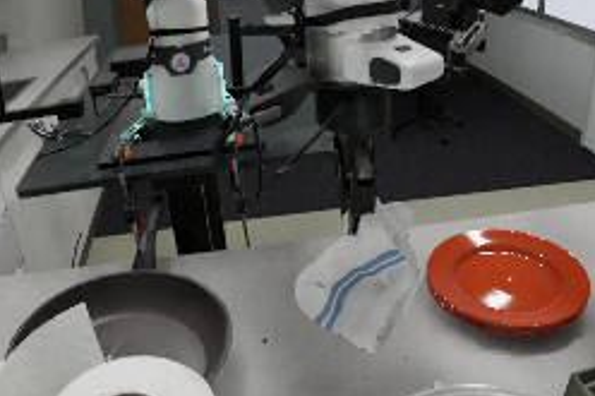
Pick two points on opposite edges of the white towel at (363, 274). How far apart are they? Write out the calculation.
Actual size: about 17.2 cm
Opposite edges: (328, 330), (407, 206)
Size in the image = sqrt((407 - 328)^2 + (330 - 206)^2) = 147 px
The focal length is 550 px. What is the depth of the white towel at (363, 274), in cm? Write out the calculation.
Distance from the camera = focal length * actual size / size in the image = 550 * 17.2 / 147 = 64.4 cm
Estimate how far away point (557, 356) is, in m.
0.706
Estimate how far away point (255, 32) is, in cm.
109.7
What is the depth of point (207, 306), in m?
0.730
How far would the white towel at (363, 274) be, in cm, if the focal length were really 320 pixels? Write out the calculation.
Distance from the camera = focal length * actual size / size in the image = 320 * 17.2 / 147 = 37.4 cm
